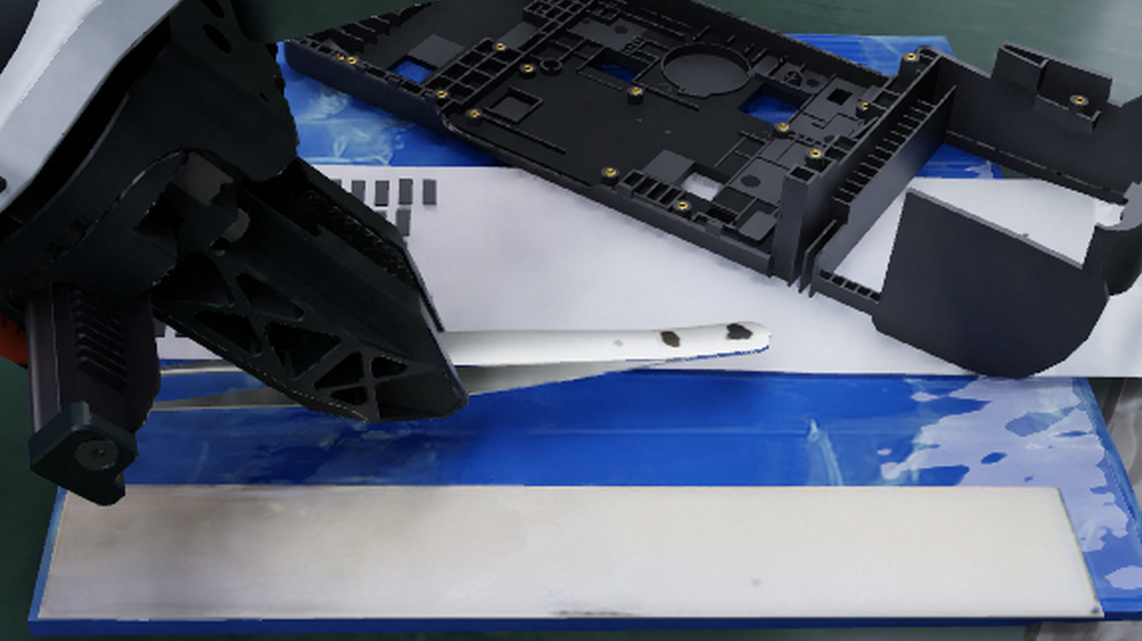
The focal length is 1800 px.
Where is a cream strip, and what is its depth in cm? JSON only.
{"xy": [342, 538], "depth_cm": 33.6}
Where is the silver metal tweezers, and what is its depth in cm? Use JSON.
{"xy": [529, 362], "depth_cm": 34.6}
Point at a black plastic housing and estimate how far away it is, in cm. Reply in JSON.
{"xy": [962, 284], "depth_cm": 36.7}
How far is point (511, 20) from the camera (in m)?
0.471
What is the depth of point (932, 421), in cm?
36.9
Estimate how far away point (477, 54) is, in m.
0.448
